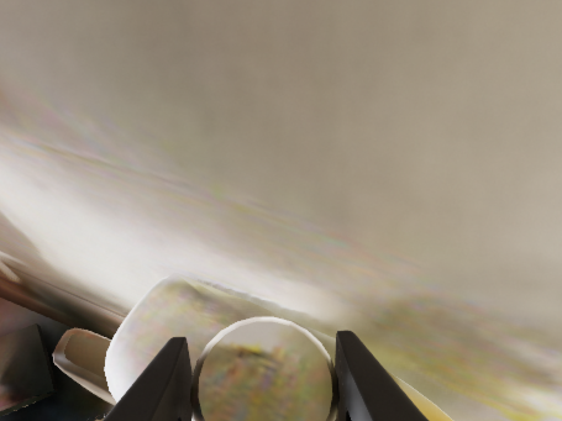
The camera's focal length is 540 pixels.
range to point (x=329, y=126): 7 cm
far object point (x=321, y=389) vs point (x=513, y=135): Point (x=321, y=389)
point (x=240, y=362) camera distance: 9 cm
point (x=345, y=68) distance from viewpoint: 6 cm
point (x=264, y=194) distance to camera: 9 cm
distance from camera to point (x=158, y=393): 8 cm
